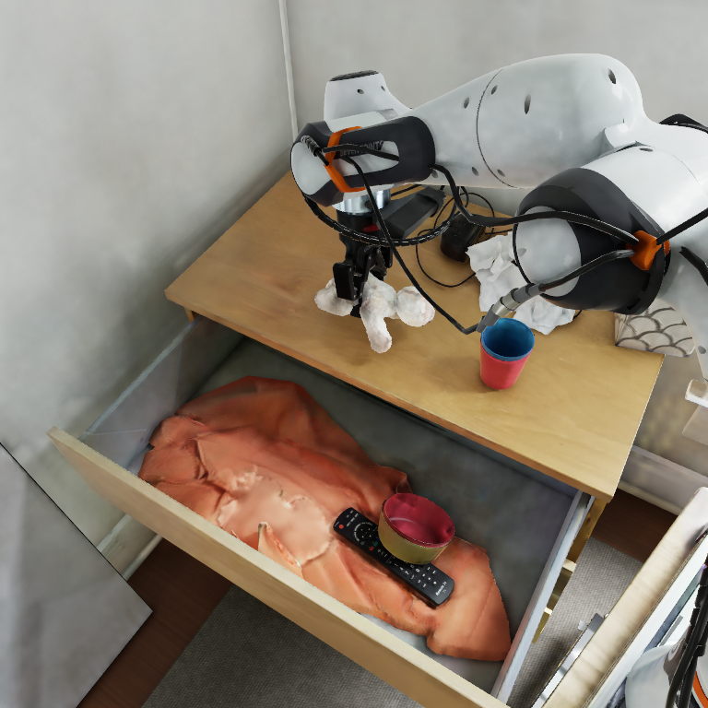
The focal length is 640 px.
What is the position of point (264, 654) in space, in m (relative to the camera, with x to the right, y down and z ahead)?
(-0.203, 0.681, 1.451)

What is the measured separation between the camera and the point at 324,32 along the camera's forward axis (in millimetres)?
1228

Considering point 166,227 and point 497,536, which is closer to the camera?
point 497,536

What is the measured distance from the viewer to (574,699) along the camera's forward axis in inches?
29.67

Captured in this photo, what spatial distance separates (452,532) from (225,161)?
0.825m

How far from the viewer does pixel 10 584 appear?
111.1 cm

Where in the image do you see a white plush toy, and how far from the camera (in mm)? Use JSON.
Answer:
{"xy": [421, 311], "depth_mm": 963}

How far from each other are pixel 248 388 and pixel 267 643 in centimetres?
62.5

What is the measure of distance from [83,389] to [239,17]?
0.734 m

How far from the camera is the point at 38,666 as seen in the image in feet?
4.090

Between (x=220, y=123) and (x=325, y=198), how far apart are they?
56.3 centimetres

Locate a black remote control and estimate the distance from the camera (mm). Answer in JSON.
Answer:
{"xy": [414, 577], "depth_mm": 1001}

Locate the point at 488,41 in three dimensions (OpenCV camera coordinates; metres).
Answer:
(0.224, -0.524, 1.073)

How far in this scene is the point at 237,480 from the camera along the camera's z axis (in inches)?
42.51

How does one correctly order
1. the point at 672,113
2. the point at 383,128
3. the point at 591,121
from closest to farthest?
the point at 591,121 < the point at 383,128 < the point at 672,113

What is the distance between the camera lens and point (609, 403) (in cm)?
96.9

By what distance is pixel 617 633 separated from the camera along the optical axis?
797mm

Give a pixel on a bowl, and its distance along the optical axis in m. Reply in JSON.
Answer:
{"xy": [403, 548], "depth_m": 0.984}

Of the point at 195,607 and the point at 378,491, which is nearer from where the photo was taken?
the point at 378,491

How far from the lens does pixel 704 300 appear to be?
1.395 feet

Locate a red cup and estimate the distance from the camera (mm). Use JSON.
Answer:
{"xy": [490, 373], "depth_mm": 960}
